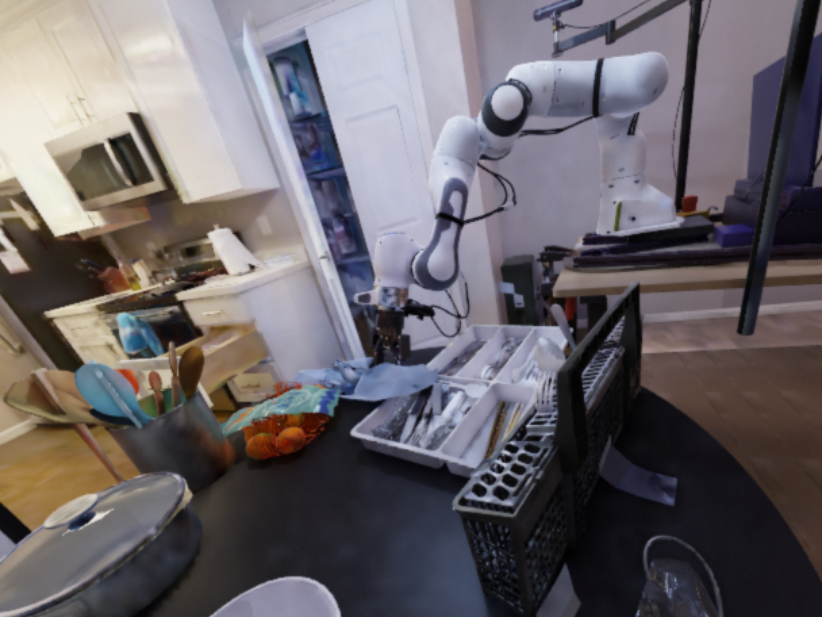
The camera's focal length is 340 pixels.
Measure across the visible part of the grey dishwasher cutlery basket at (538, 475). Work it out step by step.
Real size: about 41.2 cm
Edges: (481, 584), (639, 303)
Apparent size = sqrt((639 - 481)^2 + (584 - 303)^2) = 322 px
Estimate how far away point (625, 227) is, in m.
0.932
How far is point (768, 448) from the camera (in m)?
1.343
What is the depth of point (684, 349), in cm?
210.6
